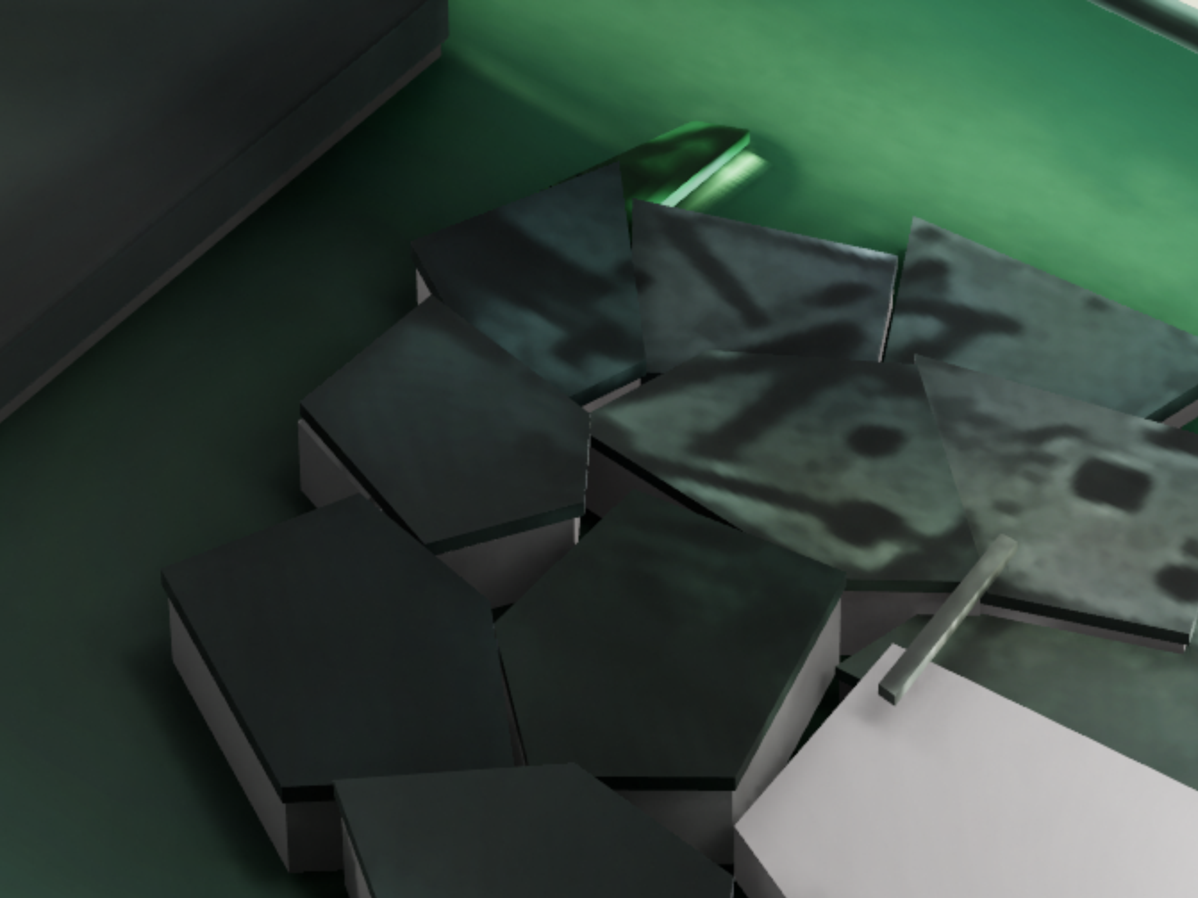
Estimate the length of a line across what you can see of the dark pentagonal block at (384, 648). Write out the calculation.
Actual span: about 4.6 cm
Opposite edges: (230, 708), (490, 608)
Span in the image = sqrt((490 - 230)^2 + (708 - 608)^2) = 279 px
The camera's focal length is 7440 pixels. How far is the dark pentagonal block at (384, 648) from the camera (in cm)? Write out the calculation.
Depth = focal length * actual span / span in the image = 7440 * 4.6 / 279 = 122.7 cm
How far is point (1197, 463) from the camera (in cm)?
120.6
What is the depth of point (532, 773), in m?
1.143
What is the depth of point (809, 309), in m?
1.241
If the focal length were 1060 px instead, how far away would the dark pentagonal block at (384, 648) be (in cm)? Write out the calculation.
Depth = focal length * actual span / span in the image = 1060 * 4.6 / 279 = 17.5 cm
